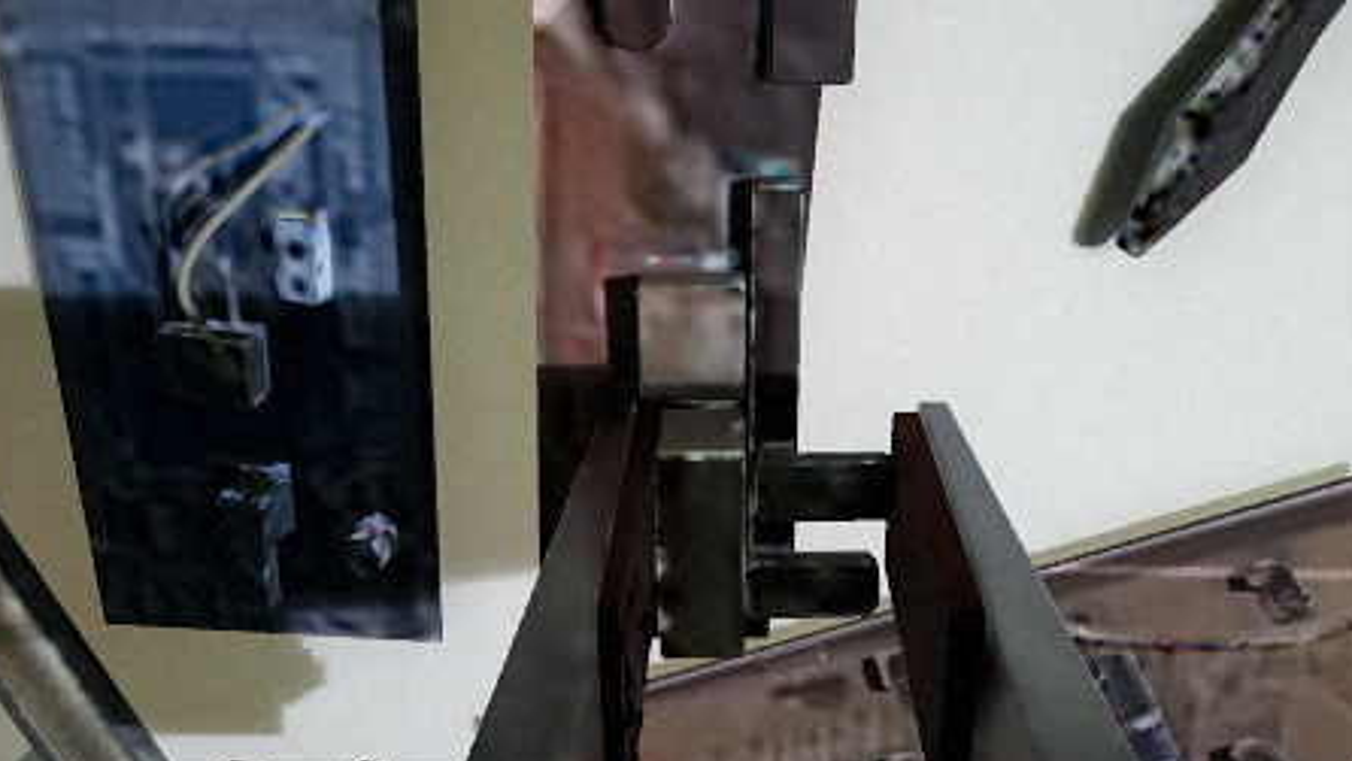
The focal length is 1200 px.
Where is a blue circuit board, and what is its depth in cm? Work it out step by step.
Position in the image: (280, 328)
Edge pixels: (48, 328), (430, 312)
Size in pixels = sqrt((430 - 48)**2 + (328 - 312)**2) = 382 px
Actual size ~ 5.5 cm
Distance = focal length * actual size / size in pixels = 1200 * 5.5 / 382 = 17.3 cm
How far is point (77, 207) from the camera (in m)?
0.164
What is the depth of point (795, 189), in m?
0.127
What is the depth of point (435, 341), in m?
0.178
